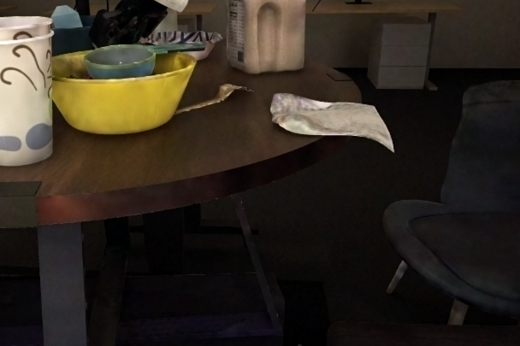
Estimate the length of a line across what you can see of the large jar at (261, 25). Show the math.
Actual span ≈ 12.3 cm
Opposite edges: (226, 25), (305, 25)
Apparent span = 305 - 226 = 79 px
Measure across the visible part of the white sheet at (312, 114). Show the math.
Actual span ≈ 13.3 cm
Opposite edges: (271, 106), (388, 130)
Apparent span = √((388 - 271)² + (130 - 106)²) = 119 px
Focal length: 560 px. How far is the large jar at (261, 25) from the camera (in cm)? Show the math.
Distance = focal length · actual span / apparent span = 560 · 12.3 / 79 = 87.2 cm
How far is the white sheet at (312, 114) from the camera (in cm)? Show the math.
Distance = focal length · actual span / apparent span = 560 · 13.3 / 119 = 62.6 cm
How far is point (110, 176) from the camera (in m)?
0.482
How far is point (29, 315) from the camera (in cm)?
101.7
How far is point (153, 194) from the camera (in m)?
0.466
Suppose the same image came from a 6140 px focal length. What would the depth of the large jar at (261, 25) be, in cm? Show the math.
Distance = focal length · actual span / apparent span = 6140 · 12.3 / 79 = 956.0 cm
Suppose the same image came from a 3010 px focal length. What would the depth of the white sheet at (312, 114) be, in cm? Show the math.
Distance = focal length · actual span / apparent span = 3010 · 13.3 / 119 = 336.4 cm
